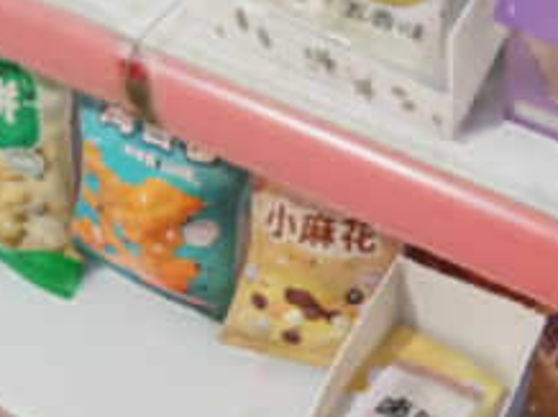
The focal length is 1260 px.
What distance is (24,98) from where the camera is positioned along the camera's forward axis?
3.061ft

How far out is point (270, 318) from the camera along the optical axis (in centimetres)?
93.5

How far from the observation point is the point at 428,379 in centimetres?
83.0

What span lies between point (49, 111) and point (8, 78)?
0.125 ft

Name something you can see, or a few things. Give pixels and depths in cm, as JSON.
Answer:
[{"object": "small snack packet", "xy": [423, 408], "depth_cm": 81.7}]

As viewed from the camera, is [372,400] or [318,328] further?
[318,328]

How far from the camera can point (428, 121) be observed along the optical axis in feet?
1.858

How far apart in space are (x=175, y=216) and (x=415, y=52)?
0.373 m

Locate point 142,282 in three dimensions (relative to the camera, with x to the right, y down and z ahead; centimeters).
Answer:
(-10.4, 5.6, 98.2)

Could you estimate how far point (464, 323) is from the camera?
831 mm

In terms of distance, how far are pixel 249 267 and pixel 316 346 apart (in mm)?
77

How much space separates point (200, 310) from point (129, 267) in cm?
6.4

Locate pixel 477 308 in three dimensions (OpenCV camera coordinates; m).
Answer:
(0.127, 0.064, 0.809)

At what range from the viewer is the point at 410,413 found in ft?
2.666

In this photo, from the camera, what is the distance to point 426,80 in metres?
0.594

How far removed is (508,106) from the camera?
0.566m

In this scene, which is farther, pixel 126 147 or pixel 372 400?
pixel 126 147
